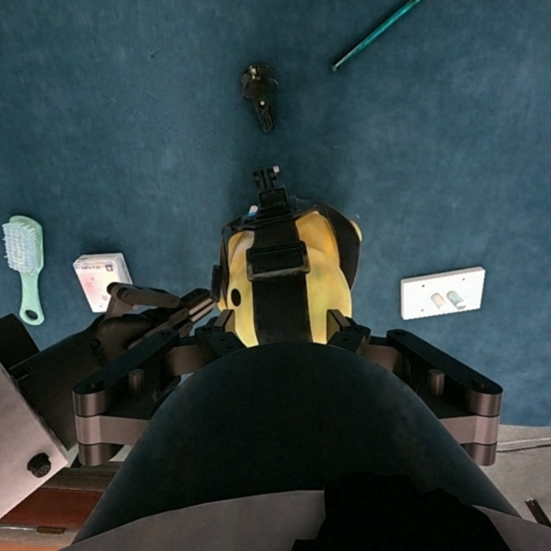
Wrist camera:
> Distance from the end of the fingers to the white flat board located at (426, 294), please. Tell me briefly.
It's 28.1 cm.
> Is the black staple remover located at (260, 91) inside 10 cm of the manipulator's finger tips? Return a boolean.
false
> fingertips to the light green brush located at (19, 249) under 60 cm? Return a boolean.
true
> Which side of the fingers is the green pencil located at (356, 48) on, and how far over? Tell me briefly.
Roughly 7.0 cm to the right.
> Is the gripper currently to the right of the spot at (77, 109), so that it must move left? Return a boolean.
true
> Would the green pencil located at (356, 48) remain out ahead of the end effector after it moves 28 cm forward? Return a boolean.
false
